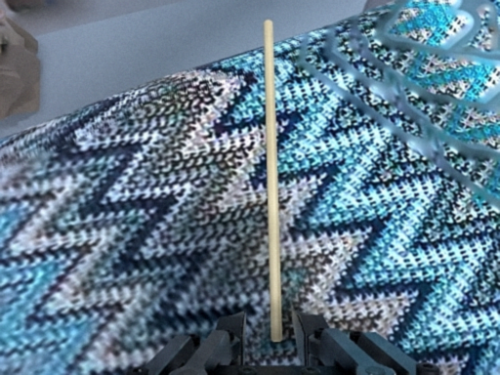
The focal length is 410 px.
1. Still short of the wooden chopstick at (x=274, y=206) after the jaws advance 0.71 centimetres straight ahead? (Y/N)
Y.
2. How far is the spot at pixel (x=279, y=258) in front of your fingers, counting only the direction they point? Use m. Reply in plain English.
Only counting the approach direction, the spot at pixel (x=279, y=258) is forward of the fingertip plane by 0.013 metres.
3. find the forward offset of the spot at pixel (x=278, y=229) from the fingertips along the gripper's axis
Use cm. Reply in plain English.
Projected onto the approach axis, the distance from the fingertips to the spot at pixel (x=278, y=229) comes to 1.6 centimetres.
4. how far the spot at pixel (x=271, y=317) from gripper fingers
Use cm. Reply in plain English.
The gap from the gripper tips to the spot at pixel (x=271, y=317) is around 0.6 centimetres.
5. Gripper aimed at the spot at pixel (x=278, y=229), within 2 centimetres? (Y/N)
N.
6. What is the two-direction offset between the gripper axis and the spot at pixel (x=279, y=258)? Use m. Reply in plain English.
The sideways and vertical offset from the gripper's axis to the spot at pixel (x=279, y=258) is 0.007 metres right and 0.028 metres up.
